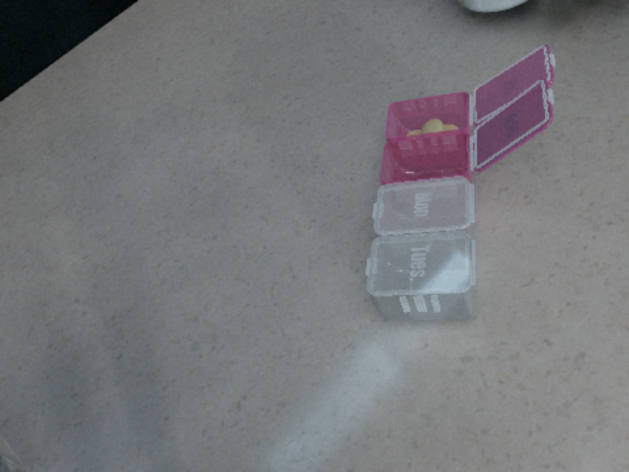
the plastic pill container seen at column 442, row 255 camera range: 22 cm.
the spot at column 292, row 290 camera range: 26 cm.
the spot at column 418, row 395 camera range: 22 cm.
the spot at column 81, row 275 camera range: 31 cm.
the spot at column 353, row 245 camera range: 27 cm.
the spot at column 19, row 287 camera range: 32 cm.
camera range to the spot at column 516, row 234: 25 cm.
